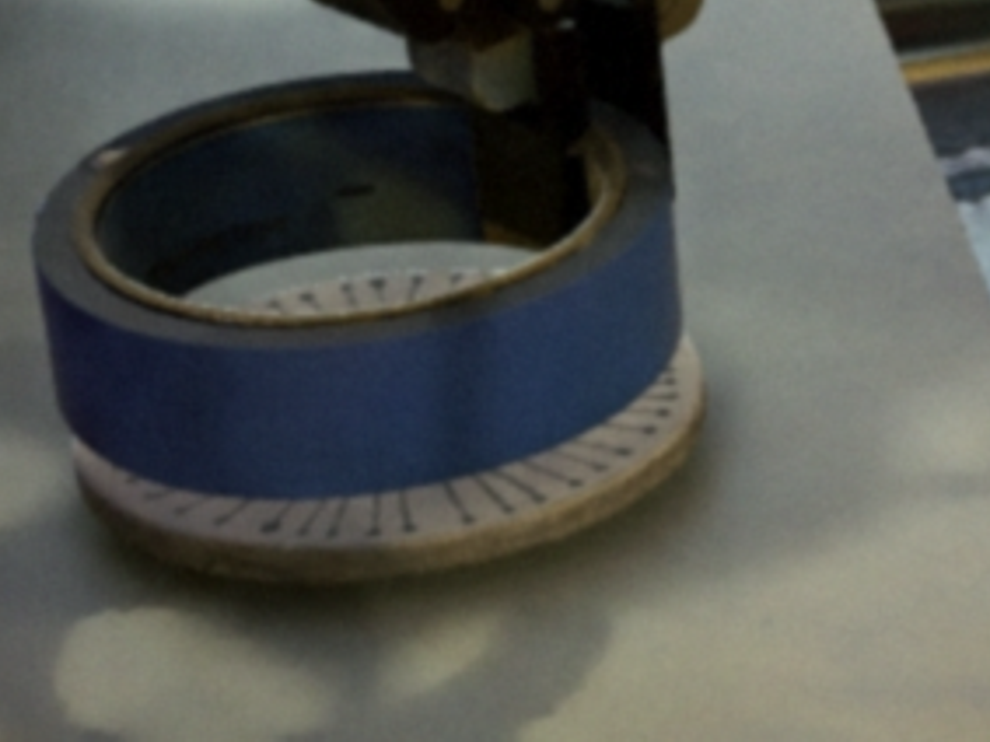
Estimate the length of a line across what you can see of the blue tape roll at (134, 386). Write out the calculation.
True span ≈ 9.2 cm
Opposite edges: (45, 323), (675, 244)
Apparent span = √((675 - 45)² + (323 - 244)²) = 635 px
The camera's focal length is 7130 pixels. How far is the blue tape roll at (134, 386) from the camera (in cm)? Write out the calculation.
Depth = focal length · true span / apparent span = 7130 · 9.2 / 635 = 103.3 cm
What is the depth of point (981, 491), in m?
1.14
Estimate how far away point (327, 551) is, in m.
1.12
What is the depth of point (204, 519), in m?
1.14
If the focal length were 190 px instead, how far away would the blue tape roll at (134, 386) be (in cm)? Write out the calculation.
Depth = focal length · true span / apparent span = 190 · 9.2 / 635 = 2.8 cm
